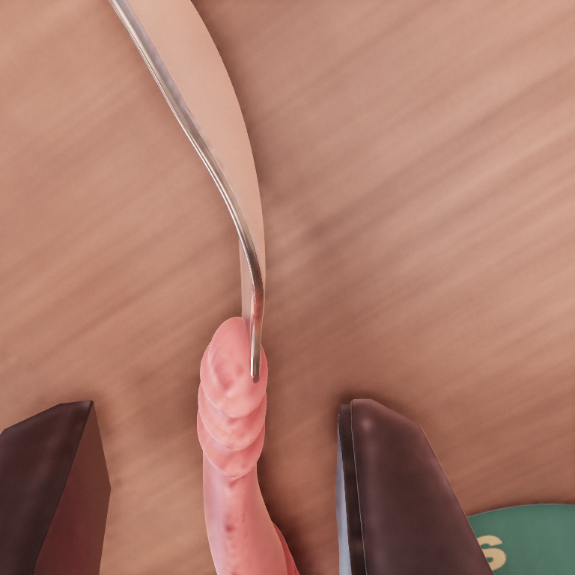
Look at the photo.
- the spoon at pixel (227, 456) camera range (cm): 8.3
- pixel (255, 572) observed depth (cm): 9.5
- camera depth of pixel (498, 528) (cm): 11.9
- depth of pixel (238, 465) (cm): 8.2
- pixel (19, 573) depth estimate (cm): 7.3
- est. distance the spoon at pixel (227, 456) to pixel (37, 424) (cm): 3.0
